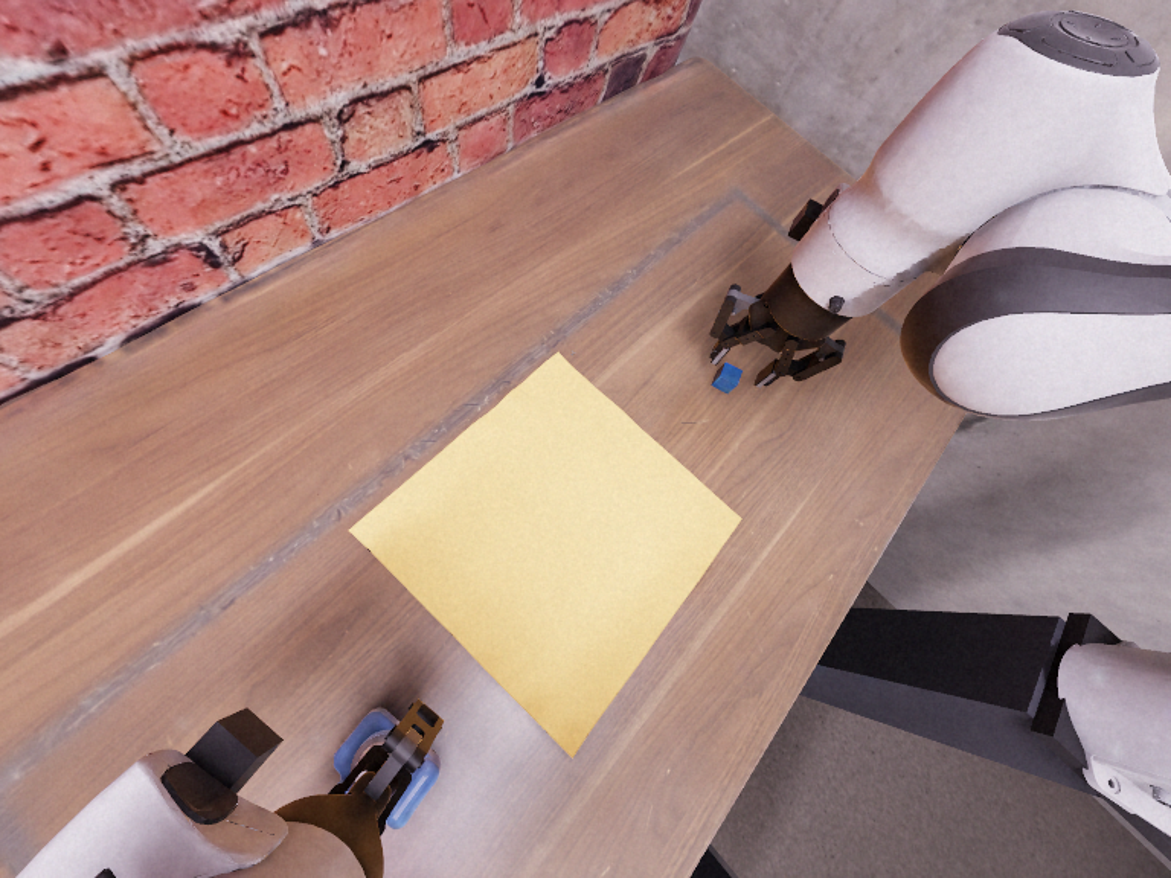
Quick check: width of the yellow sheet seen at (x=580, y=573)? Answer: About 30.1 cm.
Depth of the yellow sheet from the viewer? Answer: About 44.7 cm.
